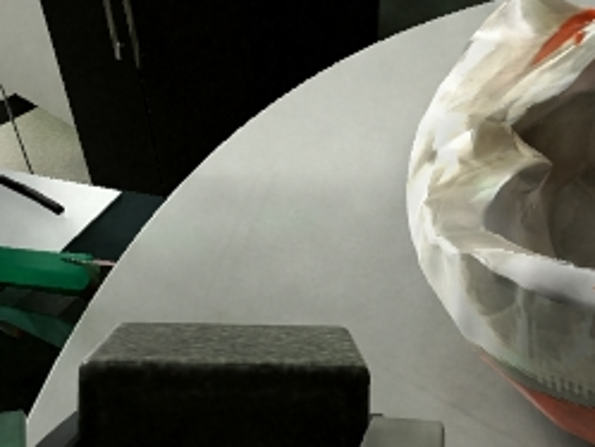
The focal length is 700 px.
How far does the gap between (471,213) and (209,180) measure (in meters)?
0.166

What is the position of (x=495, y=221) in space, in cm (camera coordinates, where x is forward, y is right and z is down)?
(28.4, 7.9, -0.2)

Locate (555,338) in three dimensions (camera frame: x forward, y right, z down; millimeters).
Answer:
(226, 80, 35)

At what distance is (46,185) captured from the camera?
539mm

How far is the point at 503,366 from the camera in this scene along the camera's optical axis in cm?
25.2

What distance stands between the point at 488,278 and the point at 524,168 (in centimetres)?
9.4

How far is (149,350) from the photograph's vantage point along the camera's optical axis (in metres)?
0.126

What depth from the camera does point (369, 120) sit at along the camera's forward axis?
43.0cm

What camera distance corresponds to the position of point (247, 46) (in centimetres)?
101.5

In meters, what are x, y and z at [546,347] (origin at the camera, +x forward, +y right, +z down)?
(0.230, 0.078, 0.039)

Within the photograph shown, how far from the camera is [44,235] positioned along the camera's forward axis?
496mm

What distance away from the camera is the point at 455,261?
0.246m

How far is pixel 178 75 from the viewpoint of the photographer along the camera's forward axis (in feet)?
3.858

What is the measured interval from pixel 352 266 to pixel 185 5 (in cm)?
82.8

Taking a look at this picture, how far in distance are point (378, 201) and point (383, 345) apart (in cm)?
9.3

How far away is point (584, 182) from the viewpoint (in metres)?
0.371
